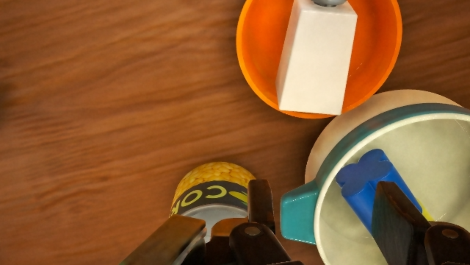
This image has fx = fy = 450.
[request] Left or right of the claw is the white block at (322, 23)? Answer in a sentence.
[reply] To reach the white block, the hand has to go right.
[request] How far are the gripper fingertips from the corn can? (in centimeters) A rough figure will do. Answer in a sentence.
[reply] The Euclidean distance from the gripper fingertips to the corn can is 12 cm.
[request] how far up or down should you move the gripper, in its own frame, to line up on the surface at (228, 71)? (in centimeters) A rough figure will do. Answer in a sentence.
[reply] The TCP, moving up or down in the gripper frame to center on the surface at (228, 71), needs to go 3 cm up.
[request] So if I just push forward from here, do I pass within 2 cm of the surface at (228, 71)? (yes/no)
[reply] no
